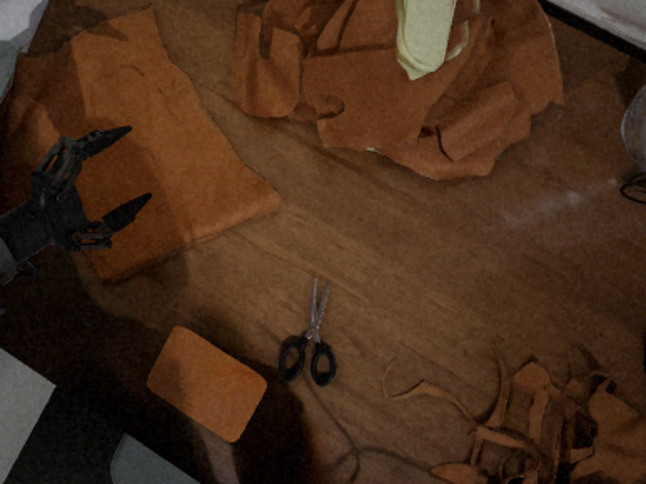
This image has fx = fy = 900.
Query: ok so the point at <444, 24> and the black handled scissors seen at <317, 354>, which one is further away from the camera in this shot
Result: the black handled scissors seen at <317, 354>
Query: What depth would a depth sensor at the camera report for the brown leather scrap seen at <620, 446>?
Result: ~93.0 cm
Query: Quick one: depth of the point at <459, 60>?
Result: ~86.5 cm
